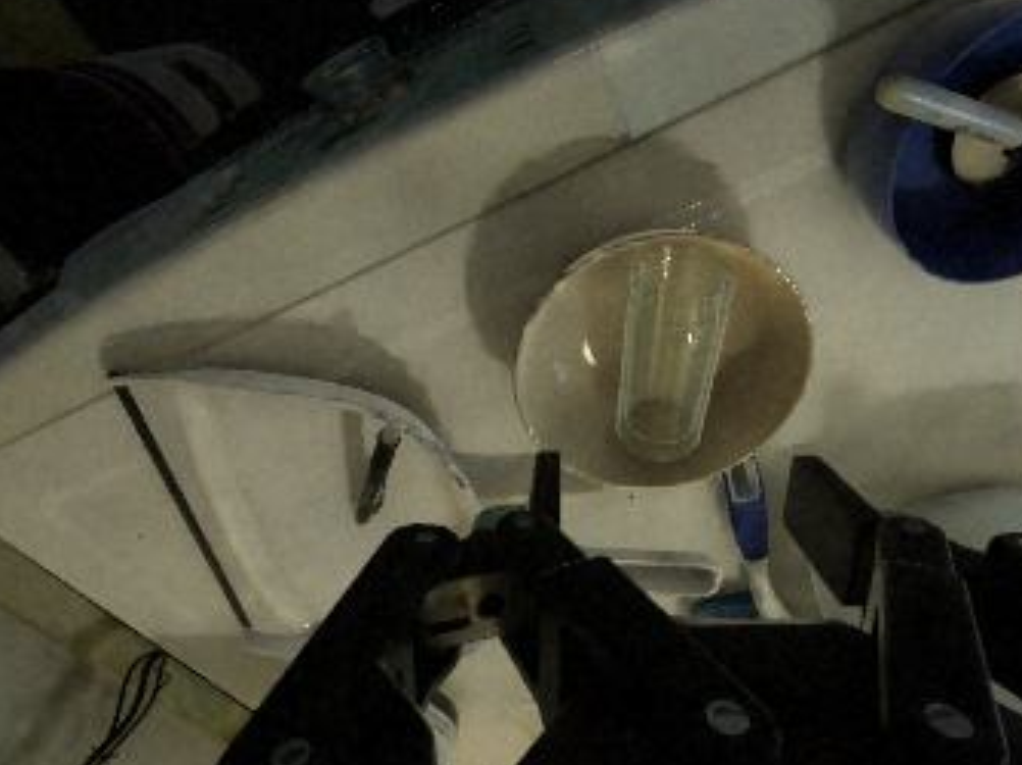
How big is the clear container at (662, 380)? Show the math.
Actual size ~ 10.7 cm
Edges: (647, 458), (689, 244)
Size in the image = sqrt((689 - 647)**2 + (458 - 244)**2) = 218 px
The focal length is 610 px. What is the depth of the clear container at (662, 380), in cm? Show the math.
Depth = focal length * actual size / size in the image = 610 * 10.7 / 218 = 29.9 cm
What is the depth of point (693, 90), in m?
0.26
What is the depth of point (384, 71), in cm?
31.1
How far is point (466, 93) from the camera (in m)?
0.26
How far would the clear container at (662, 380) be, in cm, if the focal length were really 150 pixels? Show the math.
Depth = focal length * actual size / size in the image = 150 * 10.7 / 218 = 7.4 cm
